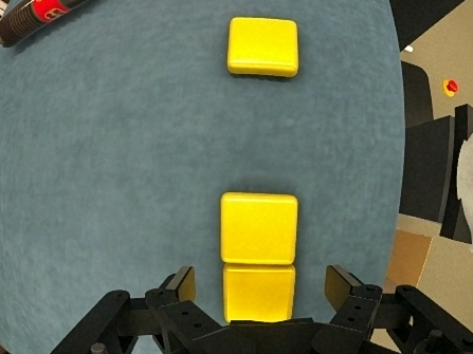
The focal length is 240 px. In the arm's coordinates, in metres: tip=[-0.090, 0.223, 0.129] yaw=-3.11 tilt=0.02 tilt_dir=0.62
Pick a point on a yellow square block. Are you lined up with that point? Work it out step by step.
Yellow square block: at (266, 237)
Where the gripper would land: (257, 252)
Gap right in the image ≈ 0.007 m
Gap up in the image ≈ 0.014 m
Image right, in the arm's axes = (cos(yaw), sin(yaw)) = (cos(-3.11), sin(-3.11)) = (-1.000, -0.032)
Image up, in the arm's axes = (-sin(yaw), cos(yaw)) = (0.032, -1.000)
Move = gap right × image right + gap up × image up = 0.007 × (-1.000, -0.032) + 0.014 × (0.032, -1.000) = (-0.007, -0.014) m
New position = tip + move = (-0.090, 0.223) + (-0.007, -0.014) = (-0.097, 0.209) m
Length of the move = √((-0.007)² + (-0.014)²) = 0.016 m
Lined up (within 0.02 m)? 0.016 < 0.02, so yes
